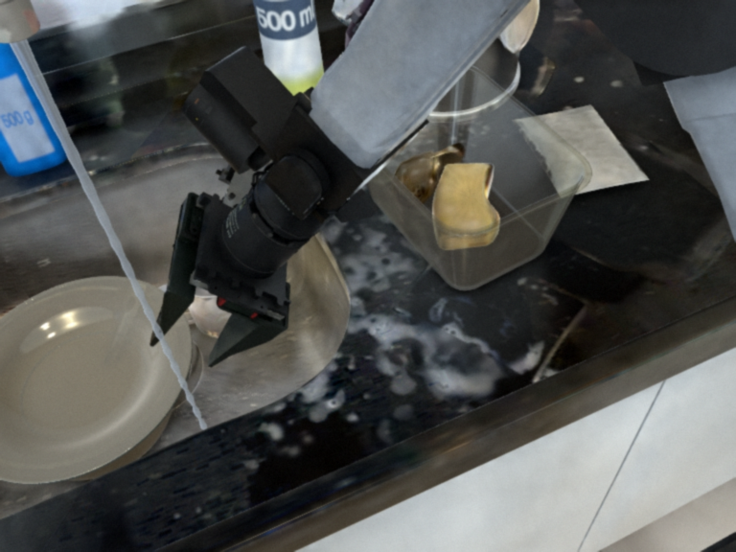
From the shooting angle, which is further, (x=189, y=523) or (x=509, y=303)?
(x=509, y=303)

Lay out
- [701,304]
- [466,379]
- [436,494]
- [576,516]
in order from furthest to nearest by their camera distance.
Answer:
[576,516]
[436,494]
[701,304]
[466,379]

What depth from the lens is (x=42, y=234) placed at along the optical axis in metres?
0.71

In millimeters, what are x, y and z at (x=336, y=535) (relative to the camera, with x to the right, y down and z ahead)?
(-27, 221, 585)

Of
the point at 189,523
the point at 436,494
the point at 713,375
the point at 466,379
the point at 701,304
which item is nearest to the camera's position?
the point at 189,523

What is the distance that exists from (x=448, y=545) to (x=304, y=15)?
55.9cm

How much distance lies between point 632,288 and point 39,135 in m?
0.56

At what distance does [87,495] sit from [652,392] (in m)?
0.52

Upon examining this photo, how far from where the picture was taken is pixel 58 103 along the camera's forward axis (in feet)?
2.37

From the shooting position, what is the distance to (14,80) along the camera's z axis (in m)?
0.62

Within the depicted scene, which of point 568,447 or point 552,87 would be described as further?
point 552,87

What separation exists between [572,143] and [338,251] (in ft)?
0.82

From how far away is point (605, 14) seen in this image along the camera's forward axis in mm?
225

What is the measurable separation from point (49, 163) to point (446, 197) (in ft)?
1.32

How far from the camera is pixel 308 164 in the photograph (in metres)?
0.40

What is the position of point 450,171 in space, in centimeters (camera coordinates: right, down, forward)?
(7.5, -9.4, 61.6)

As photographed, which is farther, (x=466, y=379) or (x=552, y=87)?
(x=552, y=87)

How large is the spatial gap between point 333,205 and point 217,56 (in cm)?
42.2

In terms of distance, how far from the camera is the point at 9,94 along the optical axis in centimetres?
62.6

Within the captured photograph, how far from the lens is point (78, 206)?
711 mm

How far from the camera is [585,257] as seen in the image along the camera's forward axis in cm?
57.5

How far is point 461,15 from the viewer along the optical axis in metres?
0.29

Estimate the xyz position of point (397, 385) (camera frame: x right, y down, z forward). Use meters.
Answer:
(0.021, 0.081, 0.503)
